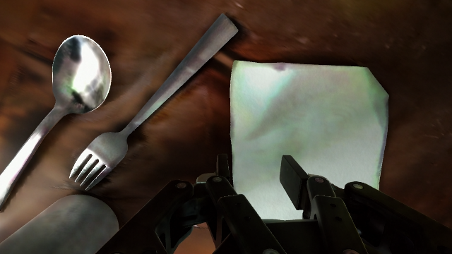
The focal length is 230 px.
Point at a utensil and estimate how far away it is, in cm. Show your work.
Location: (111, 147)
Edges: (75, 182), (233, 24)
Size in the image = √((233 - 75)² + (182 - 24)²) = 223 px
Physical size ≈ 19.3 cm
Depth = focal length · physical size / size in the image = 230 · 19.3 / 223 = 19.9 cm
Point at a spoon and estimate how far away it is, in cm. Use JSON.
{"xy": [86, 58], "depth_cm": 17.1}
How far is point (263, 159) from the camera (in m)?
0.213
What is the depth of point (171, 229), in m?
0.117
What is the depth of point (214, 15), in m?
0.184
